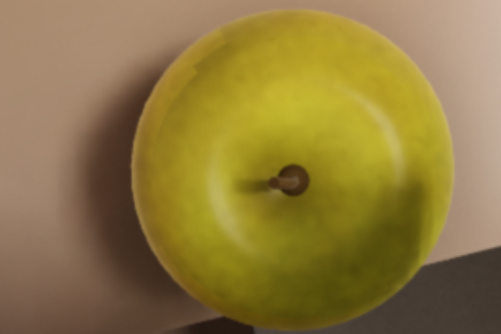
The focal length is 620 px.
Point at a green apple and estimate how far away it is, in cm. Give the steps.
Position in the image: (270, 135)
Edge pixels: (132, 170), (454, 170)
Span in pixels = 454 − 132 = 322 px
Real span ≈ 6.0 cm
Depth = focal length × real span ÷ span in pixels = 620 × 6.0 ÷ 322 = 11.6 cm
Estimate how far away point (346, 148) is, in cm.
11.0
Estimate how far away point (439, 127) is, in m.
0.116
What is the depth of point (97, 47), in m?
0.159
